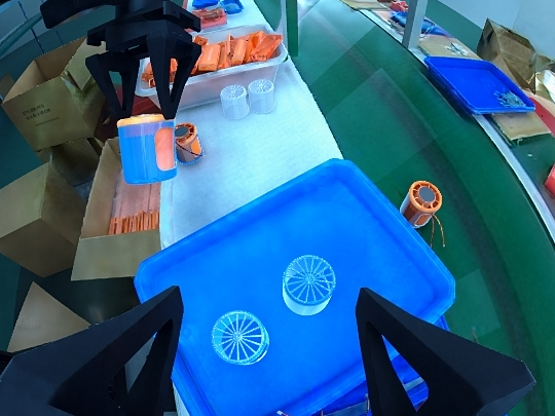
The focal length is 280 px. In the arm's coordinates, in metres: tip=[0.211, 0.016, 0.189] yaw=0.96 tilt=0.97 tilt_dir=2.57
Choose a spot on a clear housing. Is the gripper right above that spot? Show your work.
Clear housing: pixel (311, 309)
Spot straight below the gripper: (281, 341)
Gap right in the picture ≈ 0.033 m
Gap up in the picture ≈ 0.030 m
Picture right, in the arm's axes = (cos(yaw), sin(yaw)) = (cos(0.96), sin(0.96)) = (0.574, 0.819)
Picture up, in the arm's axes = (-sin(yaw), cos(yaw)) = (-0.819, 0.574)
Move = gap right × picture right + gap up × picture up = 0.033 × (0.574, 0.819) + 0.030 × (-0.819, 0.574) = (-0.006, 0.044) m
New position = tip + move = (0.211, 0.016) + (-0.006, 0.044) = (0.205, 0.060) m
Length of the move = √((-0.006)² + 0.044²) = 0.044 m
Lined up (within 0.02 m)? 0.044 ≥ 0.02, so no
